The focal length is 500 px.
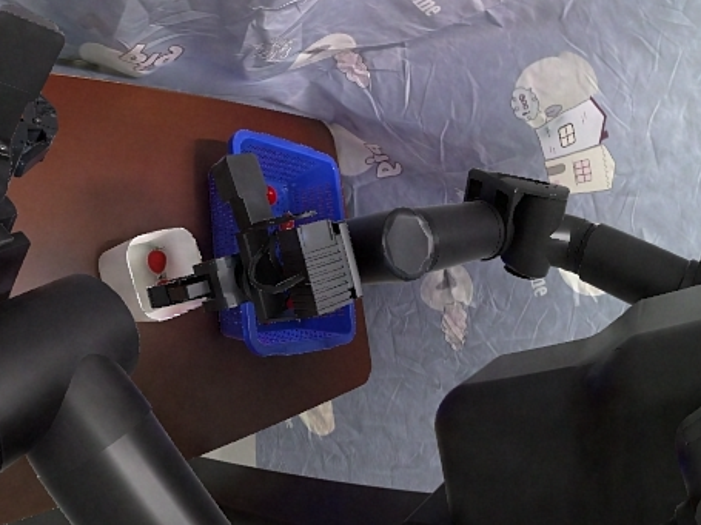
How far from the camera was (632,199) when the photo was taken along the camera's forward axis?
0.783 m

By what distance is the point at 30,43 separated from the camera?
21.9 cm

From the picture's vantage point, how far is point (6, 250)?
0.216m

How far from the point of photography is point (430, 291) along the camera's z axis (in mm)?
1064

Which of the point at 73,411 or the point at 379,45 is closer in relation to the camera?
the point at 73,411

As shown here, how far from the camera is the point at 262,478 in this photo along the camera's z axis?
691 mm

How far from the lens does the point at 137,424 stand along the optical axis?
0.740 ft

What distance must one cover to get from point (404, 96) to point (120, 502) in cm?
81.8

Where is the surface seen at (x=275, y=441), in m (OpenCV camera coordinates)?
(-0.211, 0.521, 1.370)

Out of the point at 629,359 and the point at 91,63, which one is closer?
the point at 629,359

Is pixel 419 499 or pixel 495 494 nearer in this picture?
pixel 495 494

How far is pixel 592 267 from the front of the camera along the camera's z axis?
59.9 centimetres

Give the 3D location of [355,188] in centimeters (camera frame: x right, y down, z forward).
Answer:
(1.2, -17.1, 114.5)

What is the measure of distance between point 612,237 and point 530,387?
32.6 centimetres

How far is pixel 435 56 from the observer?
825 millimetres

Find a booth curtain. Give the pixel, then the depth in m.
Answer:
(515, 110), 0.768 m

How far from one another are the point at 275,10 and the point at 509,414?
1.720ft

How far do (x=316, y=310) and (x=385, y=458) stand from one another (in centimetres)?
82.8
